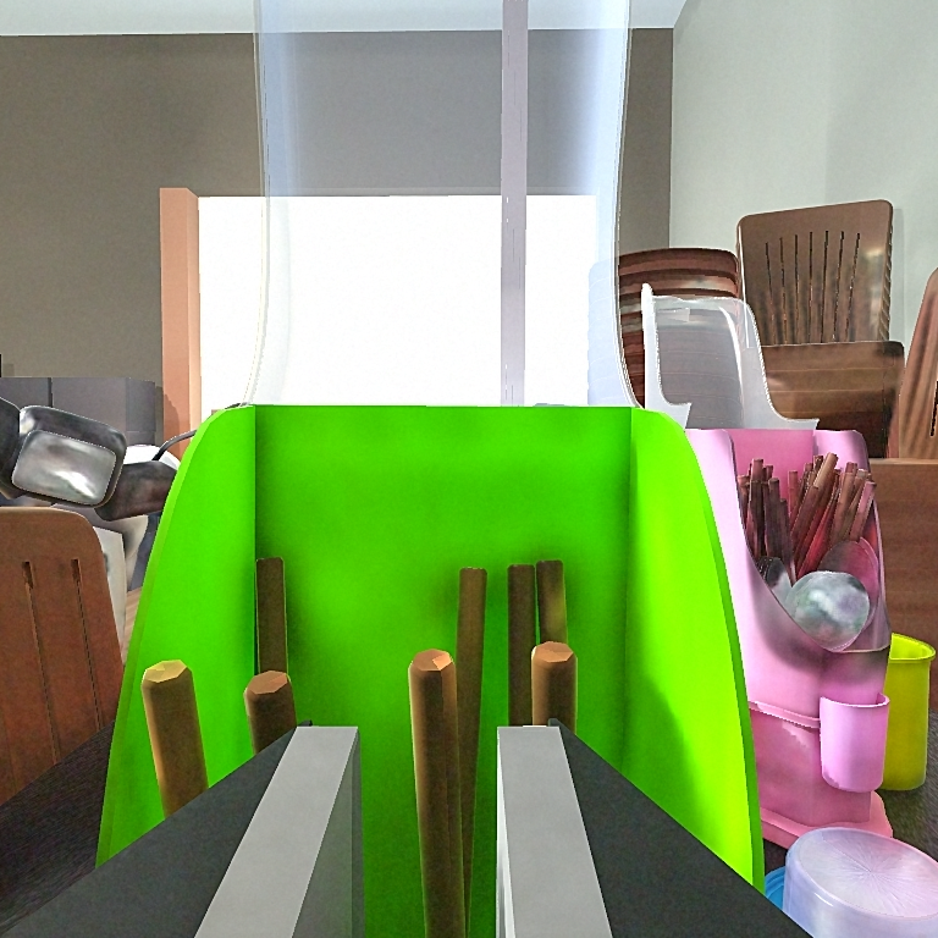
The fingertips will meet the spot at pixel column 591, row 542 after a gripper-frame move of thirty-six millimetres to the right, five millimetres up and one hundred nine millimetres forward.
Relative to the end effector, the spot at pixel column 139, row 762 falls on the left.
The lateral shift required before the jaws line up with the spot at pixel column 371, row 608 is twenty-one millimetres to the left.
Ignoring sideways offset, the chopstick at column 439, row 875 is ahead of the fingertips along the approach axis by thirty-six millimetres.
The depth of the spot at pixel column 371, row 608 is one hundred seventy-two millimetres.
The approach depth from the fingertips to the spot at pixel column 139, row 762 is about forty millimetres.
